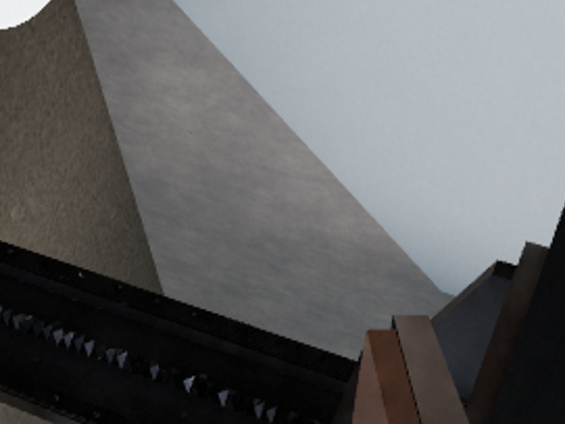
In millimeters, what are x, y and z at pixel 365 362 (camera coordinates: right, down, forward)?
(9, 16, 119)

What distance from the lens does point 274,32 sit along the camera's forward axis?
186.4 cm

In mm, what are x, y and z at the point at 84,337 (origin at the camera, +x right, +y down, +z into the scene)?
(-180, 114, 981)

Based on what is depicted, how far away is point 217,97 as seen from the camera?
2072 mm

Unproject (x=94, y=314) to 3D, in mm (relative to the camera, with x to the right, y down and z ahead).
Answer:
(-179, 98, 1031)

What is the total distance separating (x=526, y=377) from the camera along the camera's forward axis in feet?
2.166

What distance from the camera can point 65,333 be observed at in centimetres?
98.6

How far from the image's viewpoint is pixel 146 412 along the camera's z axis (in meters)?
0.970

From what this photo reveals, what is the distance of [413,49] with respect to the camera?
69.68 inches

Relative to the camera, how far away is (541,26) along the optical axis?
64.30 inches

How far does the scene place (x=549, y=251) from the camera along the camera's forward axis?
2.320 ft

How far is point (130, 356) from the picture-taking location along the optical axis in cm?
96.9
